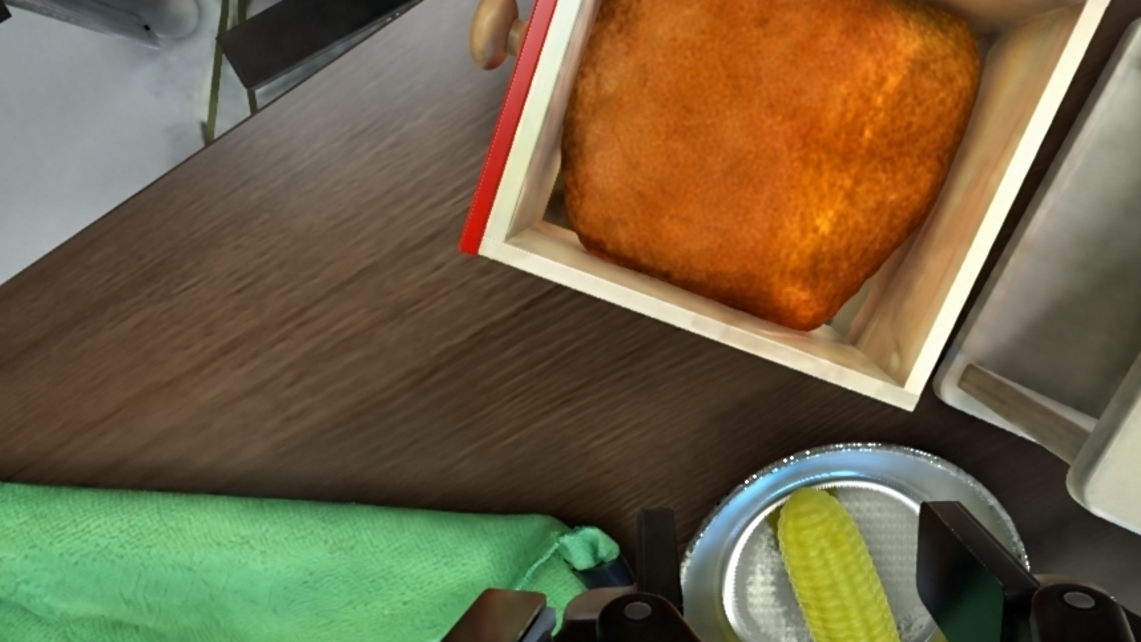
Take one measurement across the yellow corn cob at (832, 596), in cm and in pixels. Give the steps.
Real size ≈ 3.3 cm
Endpoints: (800, 609), (879, 579)
Size in the image = √((879 - 800)² + (609 - 579)²) = 85 px
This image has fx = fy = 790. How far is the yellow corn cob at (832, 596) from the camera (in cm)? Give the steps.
Depth = focal length × real size / size in the image = 790 × 3.3 / 85 = 30.7 cm
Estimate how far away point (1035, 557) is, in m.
0.322
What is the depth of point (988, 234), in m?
0.202
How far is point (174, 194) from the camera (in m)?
0.288
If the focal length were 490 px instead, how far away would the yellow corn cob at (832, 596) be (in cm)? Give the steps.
Depth = focal length × real size / size in the image = 490 × 3.3 / 85 = 19.0 cm
